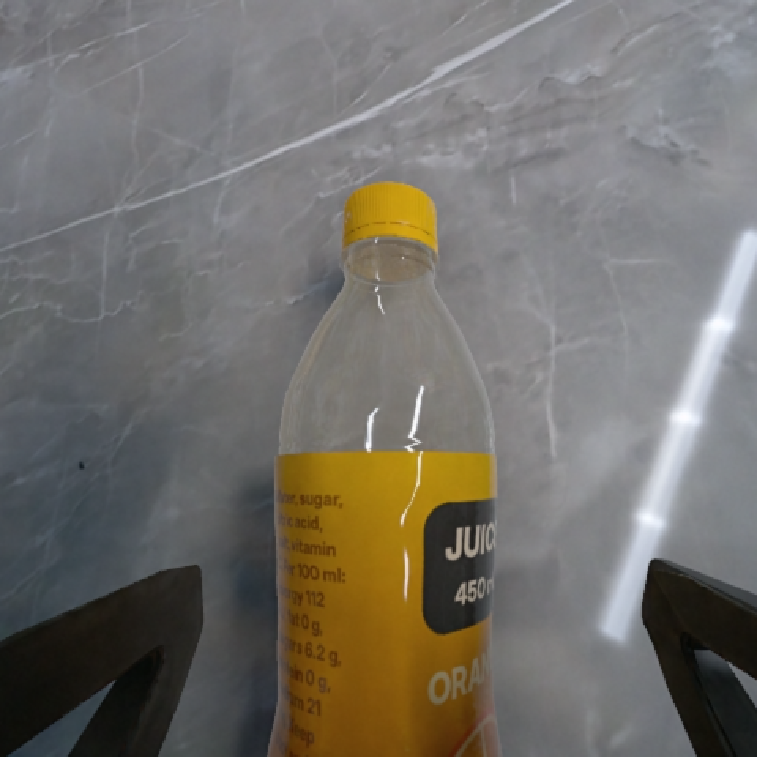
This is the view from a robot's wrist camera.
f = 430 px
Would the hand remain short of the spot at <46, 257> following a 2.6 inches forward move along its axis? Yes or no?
yes

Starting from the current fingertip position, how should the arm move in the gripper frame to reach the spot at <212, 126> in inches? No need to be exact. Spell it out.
left four inches, up five inches, forward five inches

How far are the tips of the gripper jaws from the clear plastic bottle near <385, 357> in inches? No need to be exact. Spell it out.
two inches

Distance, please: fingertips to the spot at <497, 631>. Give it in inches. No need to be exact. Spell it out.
three inches

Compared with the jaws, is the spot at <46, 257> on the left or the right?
left

